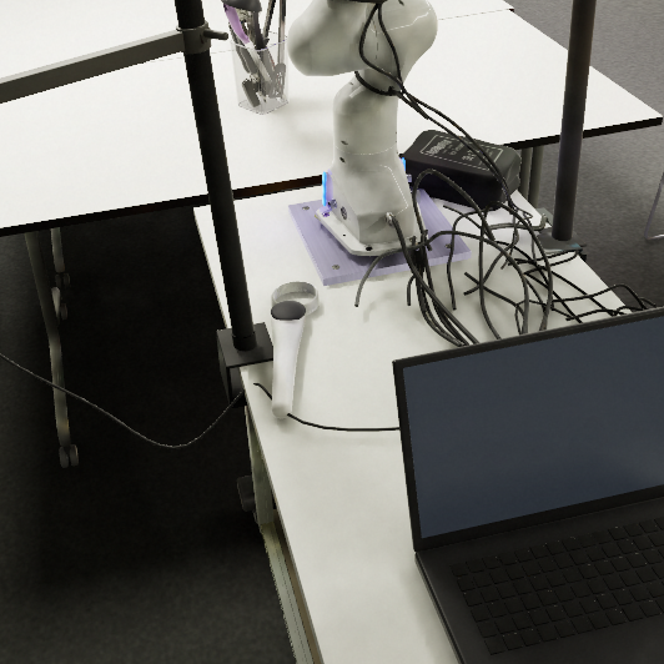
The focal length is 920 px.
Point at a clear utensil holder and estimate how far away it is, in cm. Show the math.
Pixel: (250, 71)
Endpoints: (234, 77), (288, 70)
Apparent size = √((288 - 234)² + (77 - 70)²) = 54 px
True size ≈ 12.6 cm
Depth = focal length · true size / apparent size = 920 · 12.6 / 54 = 214.7 cm
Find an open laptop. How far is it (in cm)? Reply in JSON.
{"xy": [622, 551], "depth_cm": 102.8}
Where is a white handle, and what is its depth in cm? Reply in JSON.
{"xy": [293, 321], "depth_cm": 142.2}
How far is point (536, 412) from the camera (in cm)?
103.8
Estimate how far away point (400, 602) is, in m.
1.019
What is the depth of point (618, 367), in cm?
104.3
